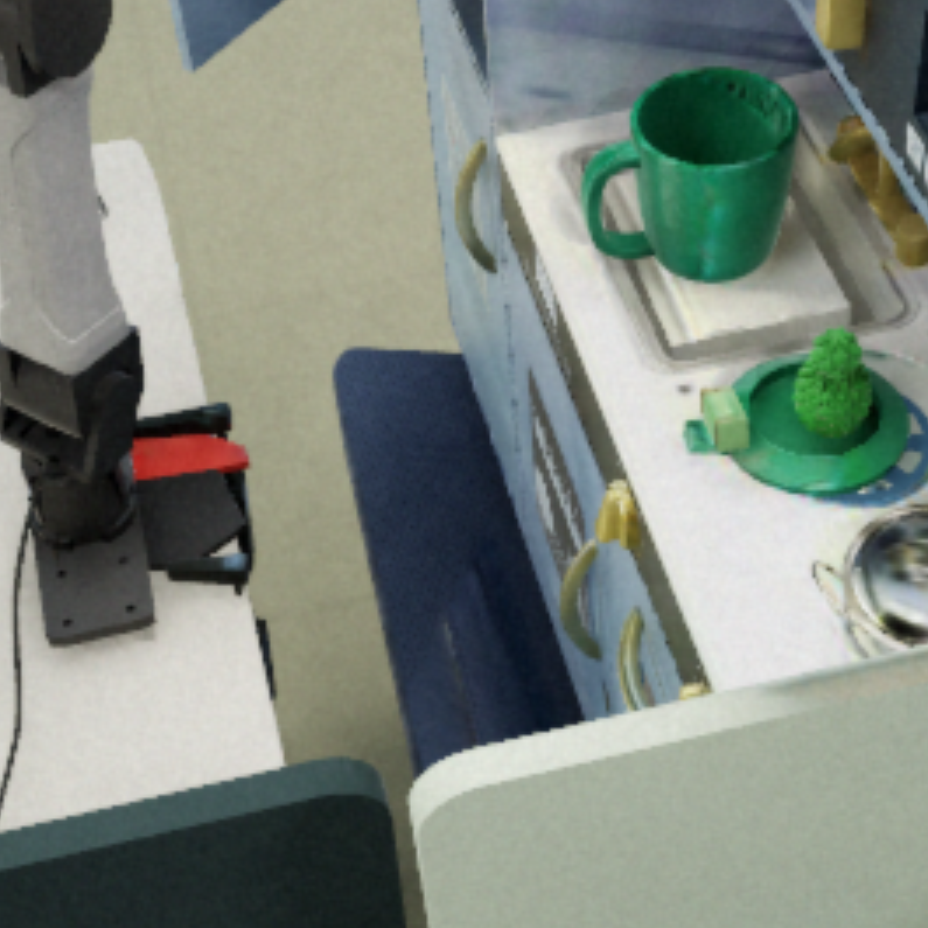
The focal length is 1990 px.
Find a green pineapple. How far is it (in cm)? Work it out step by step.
Pixel: (831, 411)
Endpoints: (815, 339), (844, 433)
Apparent size = √((844 - 815)² + (433 - 339)²) = 98 px
Actual size ≈ 5.6 cm
Depth = focal length × actual size / apparent size = 1990 × 5.6 / 98 = 113.7 cm
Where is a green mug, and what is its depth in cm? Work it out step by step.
Pixel: (712, 190)
Endpoints: (661, 268), (723, 67)
Apparent size = √((723 - 661)² + (268 - 67)²) = 210 px
Actual size ≈ 12.5 cm
Depth = focal length × actual size / apparent size = 1990 × 12.5 / 210 = 118.5 cm
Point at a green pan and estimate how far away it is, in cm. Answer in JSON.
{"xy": [768, 442], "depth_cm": 108.1}
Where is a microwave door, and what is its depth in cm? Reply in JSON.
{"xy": [905, 57], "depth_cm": 89.3}
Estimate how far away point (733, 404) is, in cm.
107.8
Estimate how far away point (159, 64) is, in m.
2.950
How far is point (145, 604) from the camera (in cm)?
123.9
